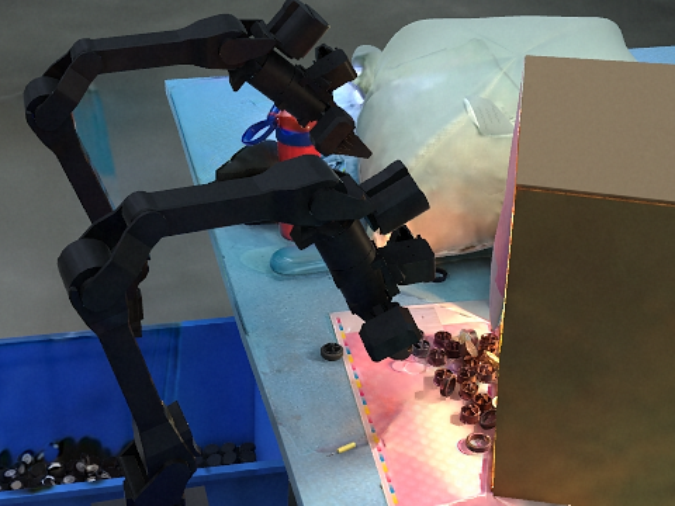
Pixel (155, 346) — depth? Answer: 2.55 meters
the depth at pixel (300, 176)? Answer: 1.37 meters
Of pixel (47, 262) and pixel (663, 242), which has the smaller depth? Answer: Pixel (663, 242)
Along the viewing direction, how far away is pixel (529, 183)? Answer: 1.41 meters
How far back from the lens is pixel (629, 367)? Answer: 1.50 meters
